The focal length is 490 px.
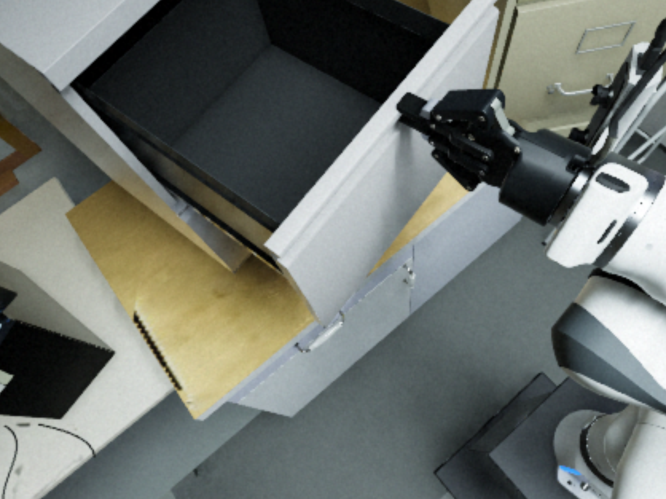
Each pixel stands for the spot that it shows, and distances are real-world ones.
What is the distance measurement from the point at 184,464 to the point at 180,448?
5.9 centimetres

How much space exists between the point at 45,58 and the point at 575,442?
3.260ft

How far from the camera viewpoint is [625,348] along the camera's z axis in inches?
16.55

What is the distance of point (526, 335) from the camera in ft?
6.196

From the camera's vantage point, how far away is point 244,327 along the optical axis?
1.090 metres

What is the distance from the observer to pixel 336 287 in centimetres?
63.4

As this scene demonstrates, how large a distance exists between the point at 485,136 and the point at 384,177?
5.81 inches

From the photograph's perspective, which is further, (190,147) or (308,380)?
(308,380)

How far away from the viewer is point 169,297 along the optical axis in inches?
44.88

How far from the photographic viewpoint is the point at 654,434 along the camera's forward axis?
2.087ft

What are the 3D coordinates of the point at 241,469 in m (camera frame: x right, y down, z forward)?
(-0.340, 0.816, 1.848)

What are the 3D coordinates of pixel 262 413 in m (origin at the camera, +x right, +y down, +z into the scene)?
(-0.273, 0.632, 1.911)

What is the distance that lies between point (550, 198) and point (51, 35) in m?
0.528

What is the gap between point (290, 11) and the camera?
774mm

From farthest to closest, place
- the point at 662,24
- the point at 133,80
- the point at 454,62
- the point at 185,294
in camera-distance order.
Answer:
the point at 185,294, the point at 133,80, the point at 454,62, the point at 662,24

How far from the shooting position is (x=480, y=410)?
71.43 inches

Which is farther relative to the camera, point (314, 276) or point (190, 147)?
point (190, 147)

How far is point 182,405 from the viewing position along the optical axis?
6.435 feet

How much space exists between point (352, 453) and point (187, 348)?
0.982 metres

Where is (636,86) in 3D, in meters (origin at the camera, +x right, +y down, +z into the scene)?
(0.203, -0.109, 0.325)

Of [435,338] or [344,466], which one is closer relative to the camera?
[344,466]

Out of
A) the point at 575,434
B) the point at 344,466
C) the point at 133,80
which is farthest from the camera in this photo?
the point at 344,466

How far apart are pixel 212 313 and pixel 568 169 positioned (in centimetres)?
88.0
